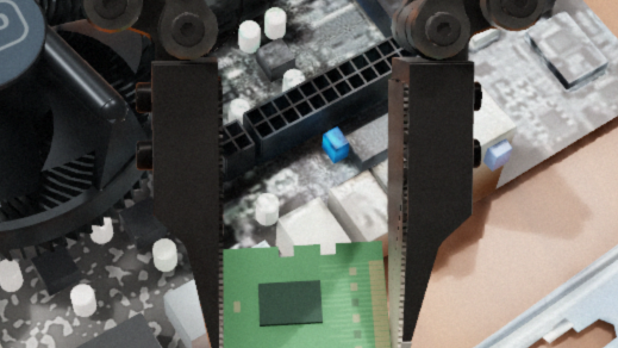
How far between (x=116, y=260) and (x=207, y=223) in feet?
0.512

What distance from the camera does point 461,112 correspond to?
238 millimetres

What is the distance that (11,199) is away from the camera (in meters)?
0.372

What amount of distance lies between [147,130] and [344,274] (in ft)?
0.404

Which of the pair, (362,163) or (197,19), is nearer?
(197,19)

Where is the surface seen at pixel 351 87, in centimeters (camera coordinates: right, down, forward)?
(1.2, -2.4, 40.2)

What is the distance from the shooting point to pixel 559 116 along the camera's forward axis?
414 millimetres

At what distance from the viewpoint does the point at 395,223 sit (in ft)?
0.813

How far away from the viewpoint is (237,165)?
15.56 inches

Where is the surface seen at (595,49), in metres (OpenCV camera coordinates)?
(0.084, -0.037, 0.420)

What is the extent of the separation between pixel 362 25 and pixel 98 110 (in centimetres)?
10.6

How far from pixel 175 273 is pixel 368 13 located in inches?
4.03

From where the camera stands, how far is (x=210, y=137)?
235 millimetres

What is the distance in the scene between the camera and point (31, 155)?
366 mm

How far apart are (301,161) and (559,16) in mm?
91

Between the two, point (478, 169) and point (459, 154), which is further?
point (478, 169)

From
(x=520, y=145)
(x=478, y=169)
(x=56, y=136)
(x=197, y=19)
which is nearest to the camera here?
(x=197, y=19)

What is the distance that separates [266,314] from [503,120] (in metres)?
0.135

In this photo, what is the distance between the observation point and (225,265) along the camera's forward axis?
262mm

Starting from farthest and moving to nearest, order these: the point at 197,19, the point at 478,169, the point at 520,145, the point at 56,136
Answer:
the point at 520,145, the point at 478,169, the point at 56,136, the point at 197,19

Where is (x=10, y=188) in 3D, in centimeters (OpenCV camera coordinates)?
(-7.6, 0.4, 35.8)

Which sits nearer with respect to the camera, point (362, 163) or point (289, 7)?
point (362, 163)

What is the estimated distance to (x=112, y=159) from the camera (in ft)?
1.176
